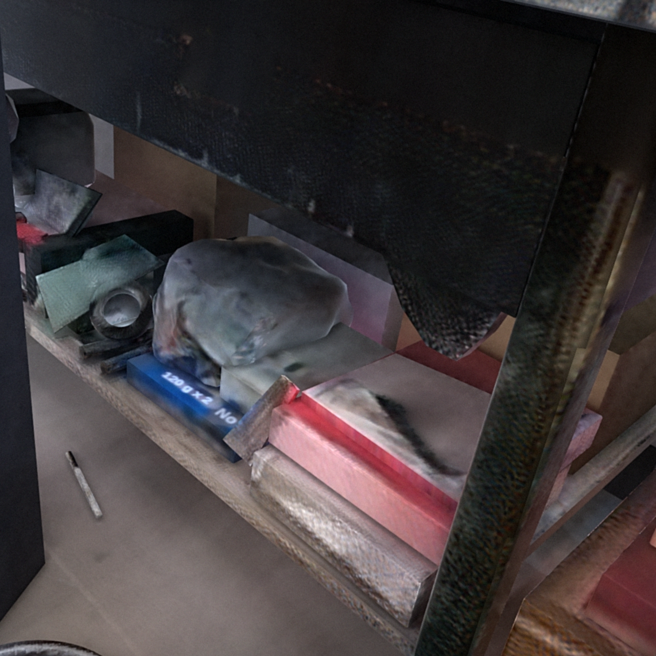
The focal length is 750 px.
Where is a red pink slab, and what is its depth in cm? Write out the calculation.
Pixel: (321, 437)
Edges: (347, 499), (378, 458)
Apparent size = sqrt((378 - 347)**2 + (499 - 458)**2) = 51 px
Physical size ~ 4.6 cm
Distance = focal length * physical size / apparent size = 750 * 4.6 / 51 = 67.6 cm
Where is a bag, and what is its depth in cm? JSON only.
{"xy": [205, 318], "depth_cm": 78.6}
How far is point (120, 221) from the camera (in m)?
1.038
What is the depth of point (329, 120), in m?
0.502
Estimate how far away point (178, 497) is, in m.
1.027
